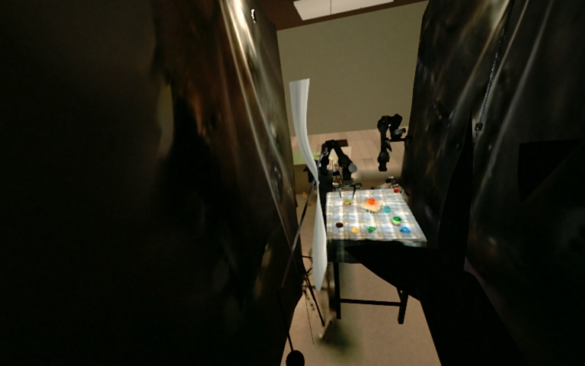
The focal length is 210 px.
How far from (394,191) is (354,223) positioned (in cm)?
45.5

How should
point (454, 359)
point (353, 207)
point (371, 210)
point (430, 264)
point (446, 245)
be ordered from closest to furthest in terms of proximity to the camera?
point (454, 359), point (446, 245), point (430, 264), point (371, 210), point (353, 207)

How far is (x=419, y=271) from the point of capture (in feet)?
2.120

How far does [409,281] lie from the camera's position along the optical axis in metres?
0.567

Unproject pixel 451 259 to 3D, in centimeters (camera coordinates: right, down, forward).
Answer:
(42.6, 20.5, 55.0)

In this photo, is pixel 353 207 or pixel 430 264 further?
pixel 353 207

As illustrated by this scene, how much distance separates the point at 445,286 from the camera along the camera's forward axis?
35.5 centimetres

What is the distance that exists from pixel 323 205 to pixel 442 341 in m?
1.650

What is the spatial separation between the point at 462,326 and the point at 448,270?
0.090m

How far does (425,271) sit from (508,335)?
36.7cm

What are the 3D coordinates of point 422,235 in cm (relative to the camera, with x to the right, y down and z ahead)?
(66.8, 27.2, 105.4)

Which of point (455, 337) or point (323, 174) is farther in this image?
point (323, 174)

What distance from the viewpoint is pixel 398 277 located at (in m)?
0.599

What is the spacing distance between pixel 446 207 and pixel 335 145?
840mm

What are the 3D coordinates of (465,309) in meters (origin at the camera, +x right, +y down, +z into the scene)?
(0.270, 0.197, 0.319)

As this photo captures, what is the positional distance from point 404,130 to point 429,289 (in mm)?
1157

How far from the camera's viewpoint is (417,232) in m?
1.082

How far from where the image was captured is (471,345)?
0.289 meters

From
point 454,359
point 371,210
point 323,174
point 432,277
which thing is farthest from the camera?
point 323,174

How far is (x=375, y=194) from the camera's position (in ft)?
4.783

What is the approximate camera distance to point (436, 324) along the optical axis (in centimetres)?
34.2

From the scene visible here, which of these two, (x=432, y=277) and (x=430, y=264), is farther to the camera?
(x=430, y=264)

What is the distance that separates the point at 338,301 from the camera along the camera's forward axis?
1397 millimetres
